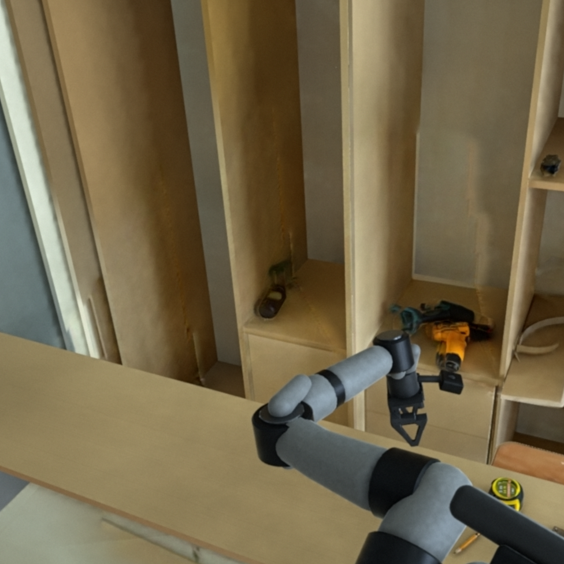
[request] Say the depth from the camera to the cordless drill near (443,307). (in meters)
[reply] 2.04
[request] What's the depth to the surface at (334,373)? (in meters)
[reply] 1.09
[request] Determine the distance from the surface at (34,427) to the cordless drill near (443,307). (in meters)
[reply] 1.14
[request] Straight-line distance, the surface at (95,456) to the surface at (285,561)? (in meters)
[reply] 0.50
